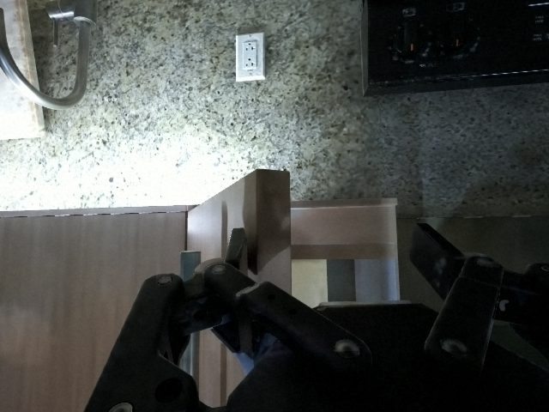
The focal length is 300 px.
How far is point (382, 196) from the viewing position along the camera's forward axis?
626mm

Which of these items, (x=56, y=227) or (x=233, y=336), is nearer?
(x=233, y=336)

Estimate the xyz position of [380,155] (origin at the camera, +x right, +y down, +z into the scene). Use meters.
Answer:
(0.226, -0.107, 0.635)

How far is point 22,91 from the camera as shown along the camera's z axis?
1.862 feet

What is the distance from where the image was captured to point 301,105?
26.50 inches

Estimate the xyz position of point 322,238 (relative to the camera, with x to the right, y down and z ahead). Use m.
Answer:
(0.060, 0.040, 0.368)

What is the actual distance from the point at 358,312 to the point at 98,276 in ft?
1.310

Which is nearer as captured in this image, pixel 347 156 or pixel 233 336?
pixel 233 336

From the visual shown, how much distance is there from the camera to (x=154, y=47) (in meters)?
0.748

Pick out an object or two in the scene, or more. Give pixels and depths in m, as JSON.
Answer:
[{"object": "faucet", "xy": [27, 87], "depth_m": 0.567}]

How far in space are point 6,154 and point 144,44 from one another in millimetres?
468

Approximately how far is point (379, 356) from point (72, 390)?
0.462 metres

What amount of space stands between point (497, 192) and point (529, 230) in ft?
0.327

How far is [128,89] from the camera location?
2.455 ft

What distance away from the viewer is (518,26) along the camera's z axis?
0.521m

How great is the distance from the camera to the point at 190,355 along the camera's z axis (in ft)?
0.539

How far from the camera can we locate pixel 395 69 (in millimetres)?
560

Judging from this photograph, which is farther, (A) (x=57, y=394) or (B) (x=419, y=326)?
(A) (x=57, y=394)
